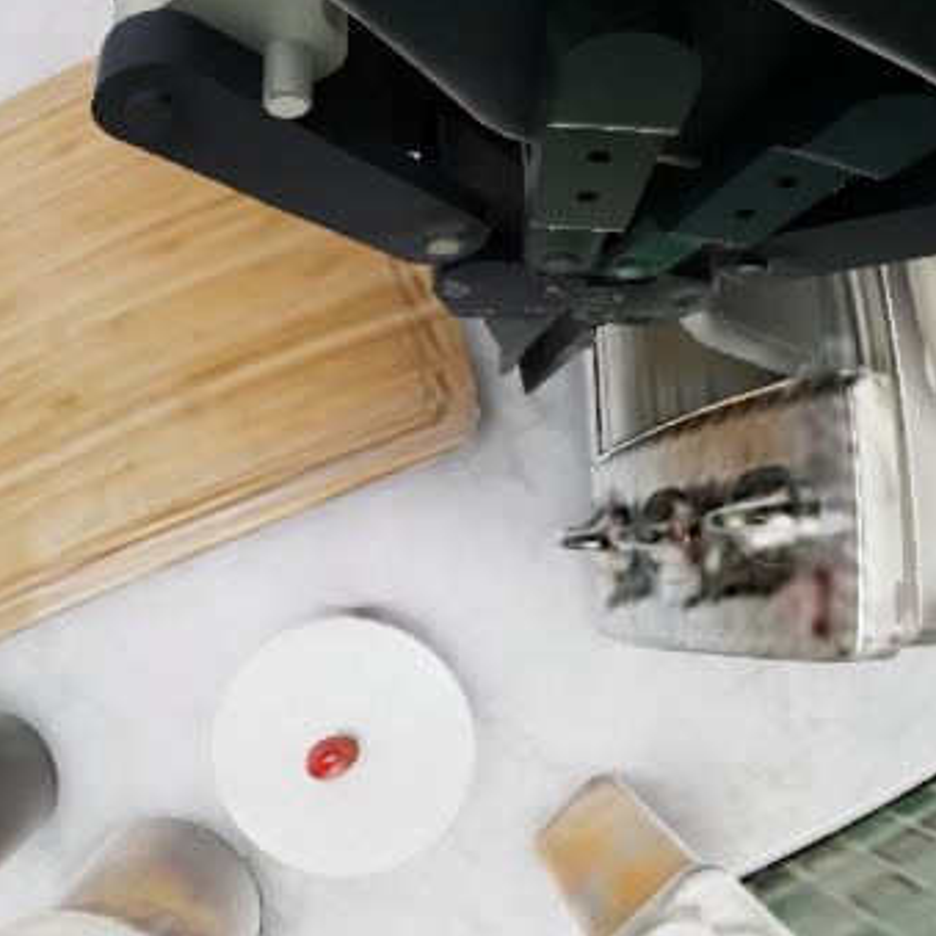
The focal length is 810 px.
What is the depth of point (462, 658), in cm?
39.4
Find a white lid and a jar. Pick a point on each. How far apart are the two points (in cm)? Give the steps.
White lid: pixel (363, 727), depth ≈ 33.4 cm
Jar: pixel (150, 879), depth ≈ 31.1 cm
Difference across the image ≈ 10.7 cm
Depth difference = 33.4 − 31.1 = 2.3 cm
Straight-line distance = √(difference across the image² + depth difference²) = √(10.7² + 2.3²) = 10.9 cm
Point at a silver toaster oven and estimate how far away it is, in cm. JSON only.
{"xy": [733, 440], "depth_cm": 23.6}
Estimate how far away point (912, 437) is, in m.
0.19
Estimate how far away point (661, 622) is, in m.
0.28
